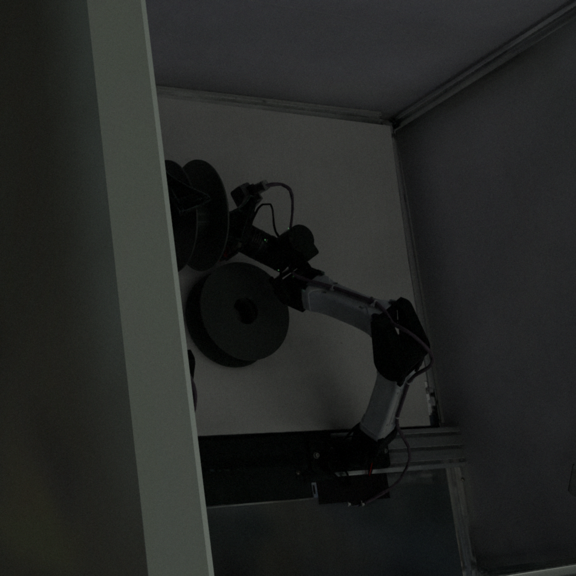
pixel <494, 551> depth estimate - 2.54 m
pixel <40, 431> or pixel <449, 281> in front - pixel <40, 431>
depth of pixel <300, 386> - 2.44 m
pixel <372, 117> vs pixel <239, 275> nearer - pixel <239, 275>
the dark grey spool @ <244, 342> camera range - 2.32 m
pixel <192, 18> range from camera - 2.24 m
